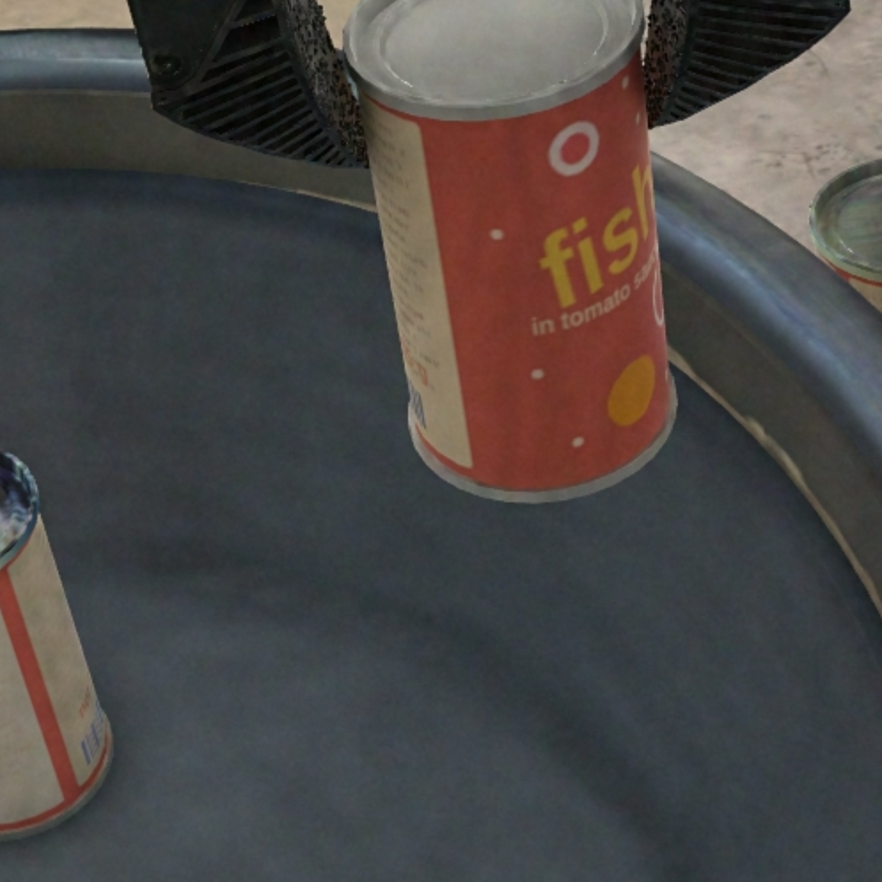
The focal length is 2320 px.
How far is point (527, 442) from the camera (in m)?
0.415
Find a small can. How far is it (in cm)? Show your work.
Pixel: (529, 302)
Edges: (381, 235), (654, 212)
Size in the image = √((654 - 381)² + (235 - 212)²) = 274 px
Real size ≈ 4.8 cm
Distance from the camera = focal length · real size / size in the image = 2320 · 4.8 / 274 = 40.6 cm
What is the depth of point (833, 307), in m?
0.463
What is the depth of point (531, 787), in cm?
56.3
